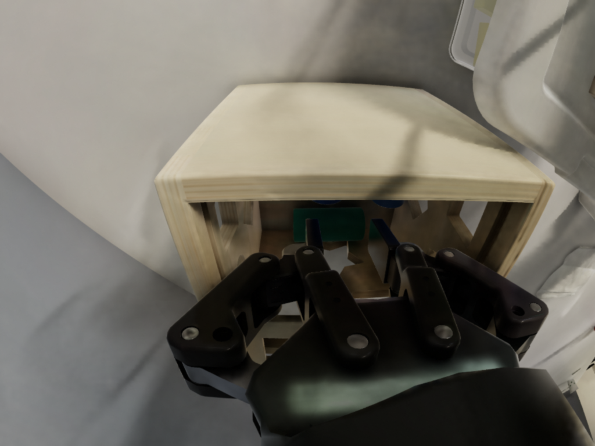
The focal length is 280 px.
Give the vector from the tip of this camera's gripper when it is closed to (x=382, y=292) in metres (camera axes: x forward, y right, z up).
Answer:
(0.037, 0.037, -0.046)

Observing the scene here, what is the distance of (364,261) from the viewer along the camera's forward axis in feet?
0.749

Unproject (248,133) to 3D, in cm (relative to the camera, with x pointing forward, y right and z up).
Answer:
(10.0, -1.8, 3.3)

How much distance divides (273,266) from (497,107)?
0.347 feet

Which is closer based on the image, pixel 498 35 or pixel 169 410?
pixel 498 35

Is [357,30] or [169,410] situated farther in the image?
[169,410]

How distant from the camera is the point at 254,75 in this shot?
7.18 inches

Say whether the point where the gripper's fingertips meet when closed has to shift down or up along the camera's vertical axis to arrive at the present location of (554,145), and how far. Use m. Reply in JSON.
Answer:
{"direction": "up", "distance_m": 0.039}

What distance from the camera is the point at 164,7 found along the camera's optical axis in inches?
5.72

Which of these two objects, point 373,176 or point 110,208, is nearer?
point 373,176

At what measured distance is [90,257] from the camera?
249mm

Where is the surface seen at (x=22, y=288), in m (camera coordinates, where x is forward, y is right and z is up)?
(0.169, -0.253, -0.060)

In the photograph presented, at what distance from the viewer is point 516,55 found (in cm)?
6.4

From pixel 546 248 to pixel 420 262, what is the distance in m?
0.360

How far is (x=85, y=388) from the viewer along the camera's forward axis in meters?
0.170

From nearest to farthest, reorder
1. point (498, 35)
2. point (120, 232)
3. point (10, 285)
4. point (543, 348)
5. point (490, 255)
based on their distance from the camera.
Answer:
point (498, 35), point (490, 255), point (10, 285), point (120, 232), point (543, 348)

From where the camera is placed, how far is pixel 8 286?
15.8 cm

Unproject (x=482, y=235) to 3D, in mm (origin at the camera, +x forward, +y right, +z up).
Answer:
(116, 88, -6)

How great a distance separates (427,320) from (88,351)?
0.275 m

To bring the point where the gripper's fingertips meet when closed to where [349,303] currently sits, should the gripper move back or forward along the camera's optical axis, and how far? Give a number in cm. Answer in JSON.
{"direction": "back", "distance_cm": 8.6}

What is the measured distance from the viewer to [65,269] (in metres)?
0.218

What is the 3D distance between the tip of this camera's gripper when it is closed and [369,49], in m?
0.131

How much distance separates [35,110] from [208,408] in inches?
13.91

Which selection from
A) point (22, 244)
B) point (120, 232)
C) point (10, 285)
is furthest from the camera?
point (120, 232)

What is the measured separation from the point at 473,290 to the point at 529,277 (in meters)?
0.375

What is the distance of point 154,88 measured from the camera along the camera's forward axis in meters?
0.183

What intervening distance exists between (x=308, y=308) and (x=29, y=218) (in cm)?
30.8
